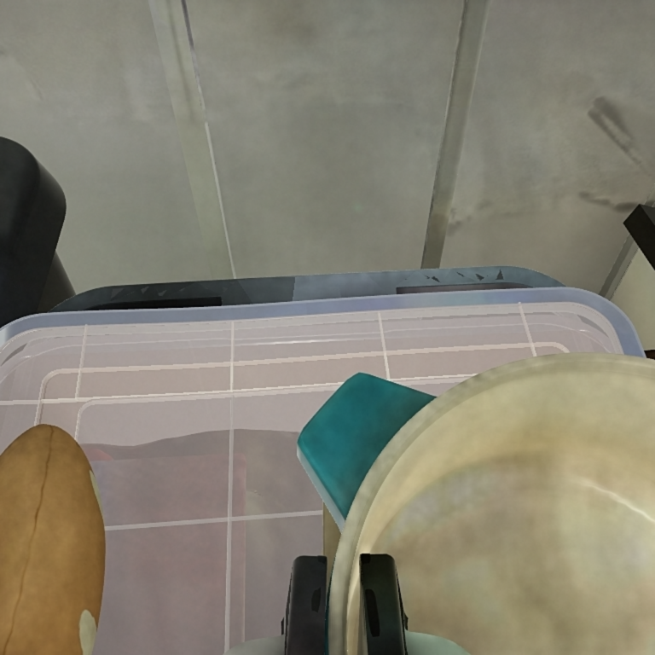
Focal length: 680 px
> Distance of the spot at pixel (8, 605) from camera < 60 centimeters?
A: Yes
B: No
A
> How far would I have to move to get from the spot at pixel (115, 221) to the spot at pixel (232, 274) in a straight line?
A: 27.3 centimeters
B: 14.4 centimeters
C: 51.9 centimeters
A
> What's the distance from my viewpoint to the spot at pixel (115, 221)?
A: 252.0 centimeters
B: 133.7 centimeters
B
